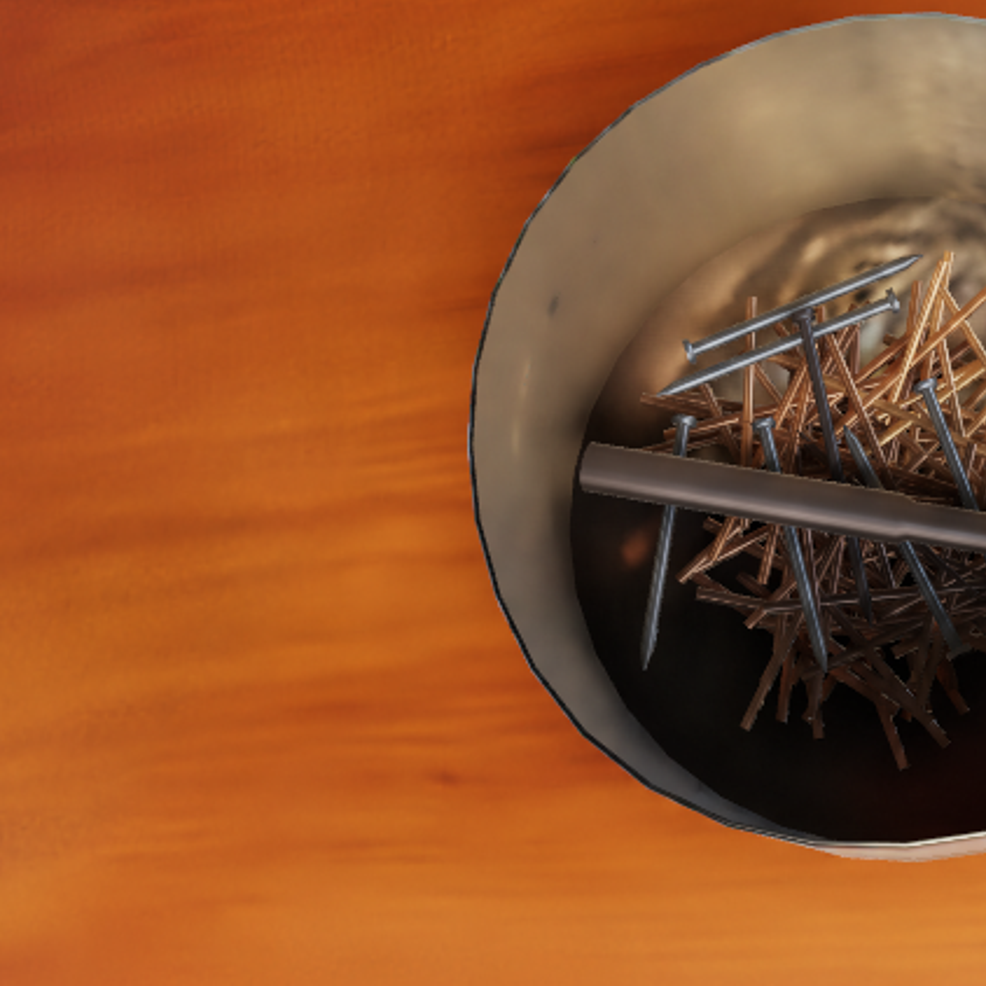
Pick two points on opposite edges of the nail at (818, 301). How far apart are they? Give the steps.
True span ≈ 3.7 cm
Edge pixels: (686, 352), (908, 267)
Span in pixels = √((908 - 686)² + (352 - 267)²) = 238 px
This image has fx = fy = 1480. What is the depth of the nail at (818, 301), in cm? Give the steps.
Depth = focal length · true span / span in pixels = 1480 · 3.7 / 238 = 23.0 cm
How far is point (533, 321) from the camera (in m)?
0.21
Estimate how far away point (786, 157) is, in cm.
22.7
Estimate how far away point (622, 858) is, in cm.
23.0
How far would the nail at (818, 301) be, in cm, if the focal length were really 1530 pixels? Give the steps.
Depth = focal length · true span / span in pixels = 1530 · 3.7 / 238 = 23.8 cm
